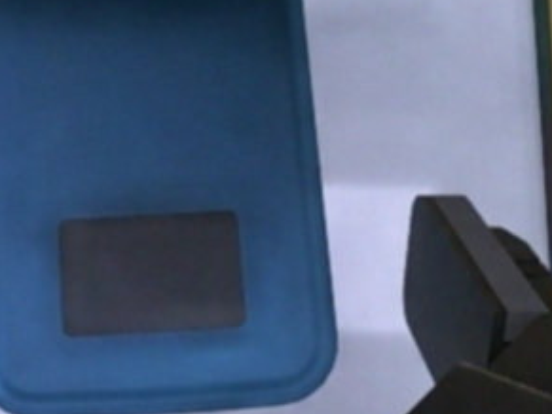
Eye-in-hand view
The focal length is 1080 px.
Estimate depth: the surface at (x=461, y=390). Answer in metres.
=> 0.109
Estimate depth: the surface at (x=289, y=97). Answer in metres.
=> 0.175
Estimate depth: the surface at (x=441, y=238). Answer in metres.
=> 0.156
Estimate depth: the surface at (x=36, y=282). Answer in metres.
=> 0.165
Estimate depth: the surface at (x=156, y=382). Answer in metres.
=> 0.165
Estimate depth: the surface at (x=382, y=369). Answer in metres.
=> 0.274
